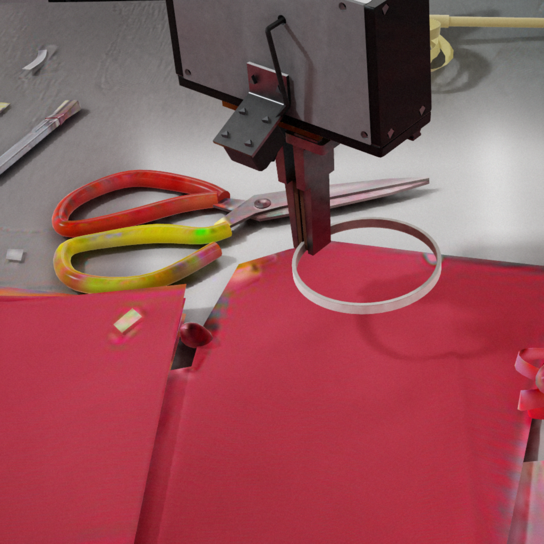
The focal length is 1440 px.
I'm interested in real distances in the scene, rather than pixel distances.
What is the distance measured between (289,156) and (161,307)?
12.0 centimetres

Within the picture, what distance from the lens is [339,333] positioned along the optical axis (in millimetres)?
815

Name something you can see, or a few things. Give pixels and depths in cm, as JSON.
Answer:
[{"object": "yellow paper flower", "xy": [466, 22], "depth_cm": 107.1}, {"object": "thin white ring", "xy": [363, 307], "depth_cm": 77.1}, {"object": "craft knife", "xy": [24, 144], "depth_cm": 100.8}, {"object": "scissors", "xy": [110, 231], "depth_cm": 90.7}]

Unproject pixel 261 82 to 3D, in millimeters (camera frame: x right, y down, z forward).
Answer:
(-6, -98, 749)

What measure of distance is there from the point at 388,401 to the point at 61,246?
250 millimetres

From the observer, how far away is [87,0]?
5.583 feet

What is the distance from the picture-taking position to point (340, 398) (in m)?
0.772

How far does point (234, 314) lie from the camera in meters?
0.837

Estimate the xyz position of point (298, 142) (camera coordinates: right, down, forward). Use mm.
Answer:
(14, -69, 761)

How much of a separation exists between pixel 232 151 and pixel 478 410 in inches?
7.33

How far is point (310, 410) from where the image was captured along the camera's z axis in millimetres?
766

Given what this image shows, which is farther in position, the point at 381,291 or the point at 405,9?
the point at 381,291

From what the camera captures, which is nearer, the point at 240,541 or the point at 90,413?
the point at 240,541

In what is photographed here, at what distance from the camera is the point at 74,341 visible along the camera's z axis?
81.6 centimetres

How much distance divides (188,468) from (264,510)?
51 millimetres

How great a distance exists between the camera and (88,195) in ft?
3.117

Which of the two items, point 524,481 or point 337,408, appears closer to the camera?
point 524,481

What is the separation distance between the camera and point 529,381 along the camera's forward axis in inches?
30.36
